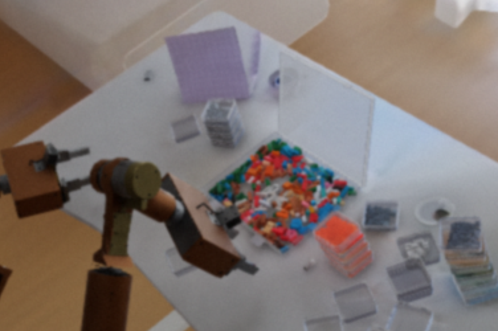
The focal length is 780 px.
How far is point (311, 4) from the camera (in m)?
2.738
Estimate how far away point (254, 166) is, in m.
1.432
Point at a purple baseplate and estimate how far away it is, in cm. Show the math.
Position in the image: (200, 73)
Opposite edges: (175, 74), (242, 60)
Size in pixels = sqrt((242 - 175)^2 + (74 - 60)^2) = 68 px
Physical size: about 14.4 cm
Distance from the camera = focal length * physical size / size in pixels = 780 * 14.4 / 68 = 165.2 cm
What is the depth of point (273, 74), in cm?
156.8
